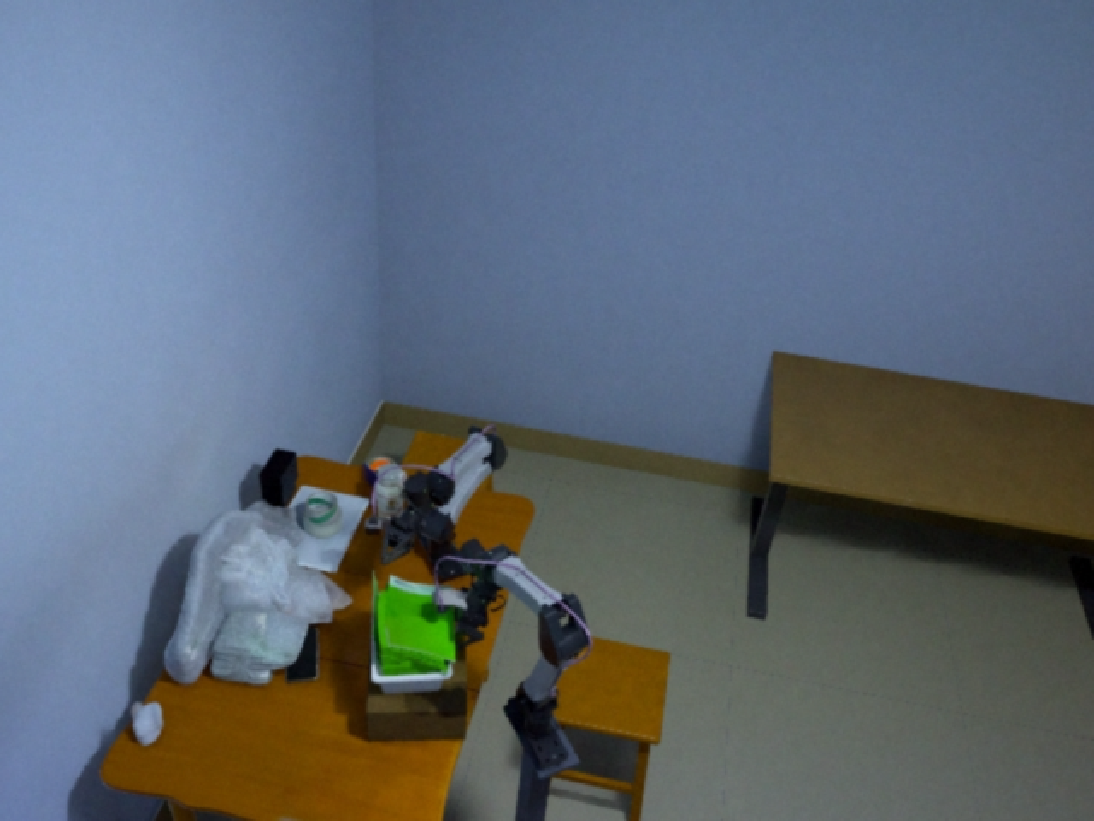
The estimated width of the folded bubble wrap bags @ column 236, row 659 is 0.20 m.
The green mailer bag @ column 404, row 614 lies at roughly 2.35 m from the camera.
